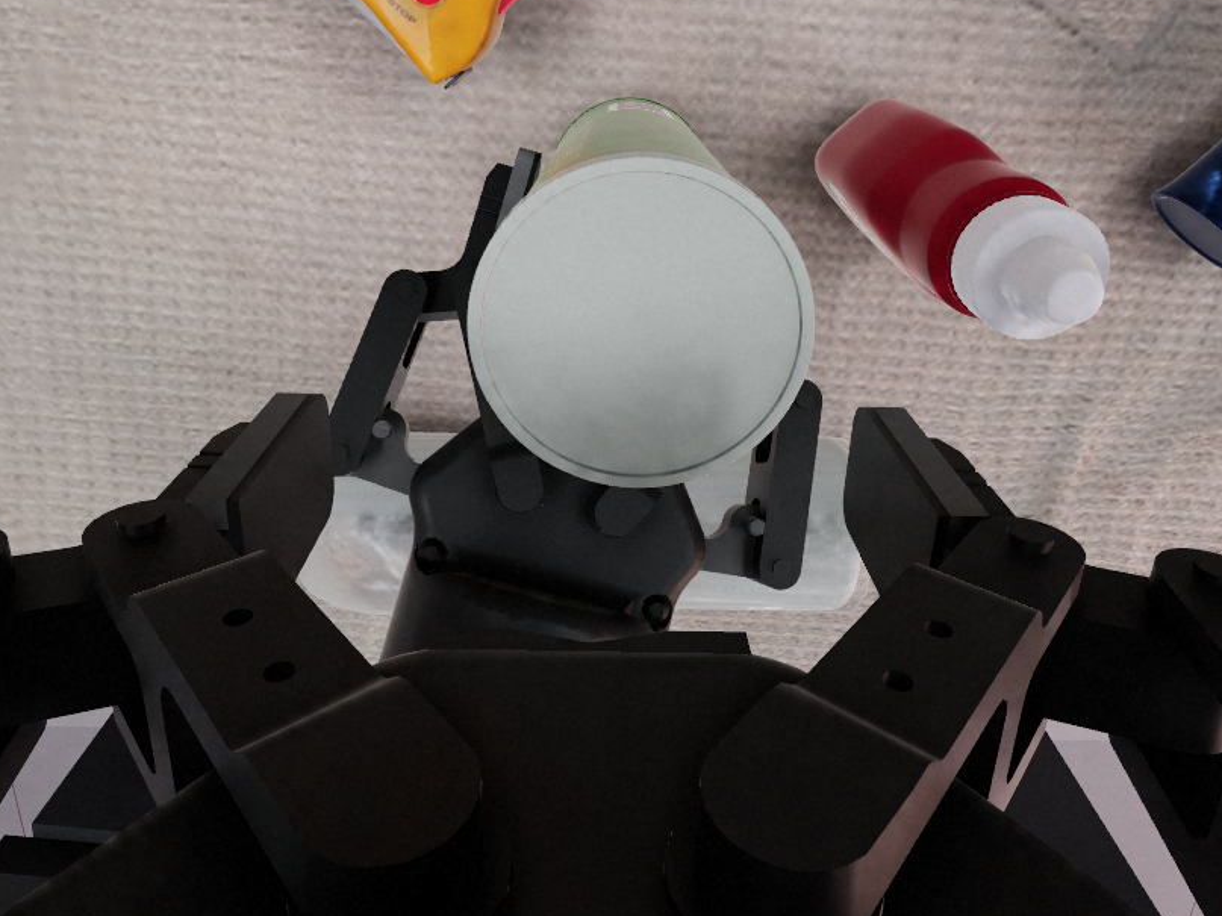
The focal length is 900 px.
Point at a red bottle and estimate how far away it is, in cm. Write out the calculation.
Location: (933, 165)
Edges: (883, 252), (976, 136)
Size in the image = √((976 - 883)² + (252 - 136)²) = 149 px
Real size ≈ 4.6 cm
Distance = focal length · real size / size in the image = 900 · 4.6 / 149 = 27.8 cm
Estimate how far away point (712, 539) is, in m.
0.257
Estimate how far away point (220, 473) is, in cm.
11.5
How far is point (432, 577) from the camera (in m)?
0.230
